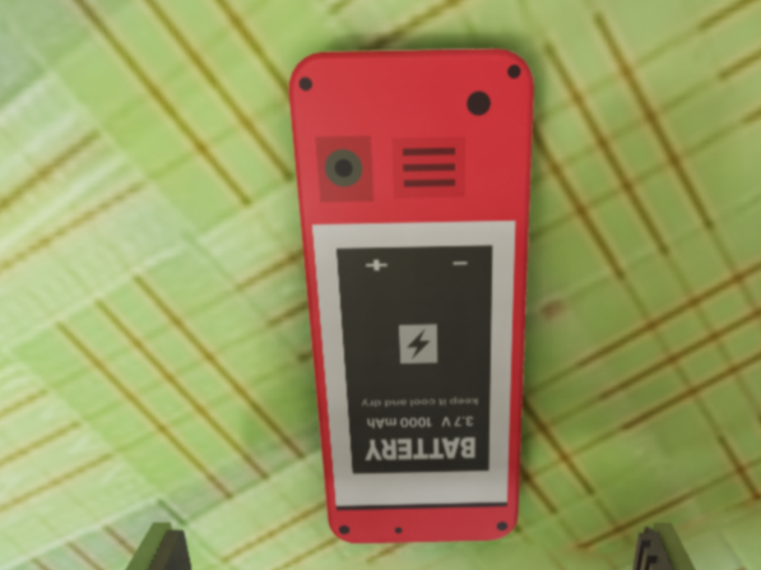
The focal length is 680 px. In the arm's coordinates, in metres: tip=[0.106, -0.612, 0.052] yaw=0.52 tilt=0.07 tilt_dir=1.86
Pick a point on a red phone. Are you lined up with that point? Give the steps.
Red phone: at (414, 209)
Spot straight below the gripper: (413, 488)
Gap right in the image ~ 0.001 m
Gap up in the image ~ 0.066 m
Image right, in the arm's axes = (cos(yaw), sin(yaw)) = (cos(0.52), sin(0.52)) = (0.868, 0.497)
Image up, in the arm's axes = (-sin(yaw), cos(yaw)) = (-0.497, 0.868)
Move = gap right * image right + gap up * image up = 0.001 * (0.868, 0.497) + 0.066 * (-0.497, 0.868) = (-0.032, 0.058) m
Target = tip + move = (0.106, -0.612) + (-0.032, 0.058) = (0.074, -0.554) m
Distance to move = sqrt((-0.032)**2 + 0.058**2) = 0.066 m
Lined up (within 0.02 m)? 0.066 >= 0.02, so no
